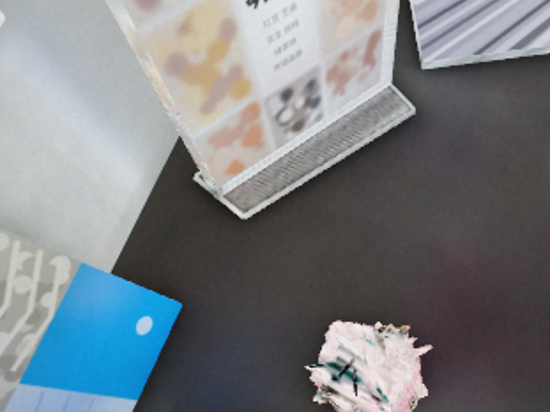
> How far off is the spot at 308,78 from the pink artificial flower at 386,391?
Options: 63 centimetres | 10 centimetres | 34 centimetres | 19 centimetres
19 centimetres
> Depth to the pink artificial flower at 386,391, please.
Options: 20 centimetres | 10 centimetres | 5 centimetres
20 centimetres
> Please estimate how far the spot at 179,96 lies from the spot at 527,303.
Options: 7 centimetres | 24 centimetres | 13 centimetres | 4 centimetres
24 centimetres
